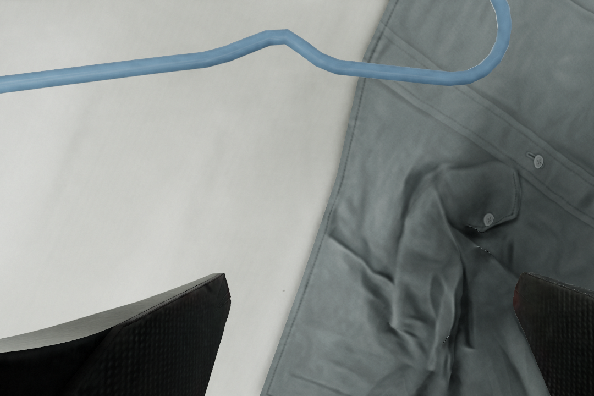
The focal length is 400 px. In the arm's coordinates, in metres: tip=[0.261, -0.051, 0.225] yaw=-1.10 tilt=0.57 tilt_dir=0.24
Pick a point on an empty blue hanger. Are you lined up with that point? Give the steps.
Empty blue hanger: pixel (1, 84)
Spot straight below the gripper: (320, 191)
Error right in the picture ≈ -0.096 m
Error up in the picture ≈ 0.052 m
Picture right, in the arm's axes = (cos(yaw), sin(yaw)) = (cos(-1.10), sin(-1.10)) = (0.454, -0.891)
Picture up, in the arm's axes = (-sin(yaw), cos(yaw)) = (0.891, 0.454)
Move = error right · picture right + error up · picture up = -0.096 · (0.454, -0.891) + 0.052 · (0.891, 0.454) = (0.003, 0.109) m
Goal = tip + move = (0.261, -0.051) + (0.003, 0.109) = (0.264, 0.058) m
Length of the move = √(0.003² + 0.109²) = 0.109 m
Lined up (within 0.02 m)? 0.109 ≥ 0.02, so no
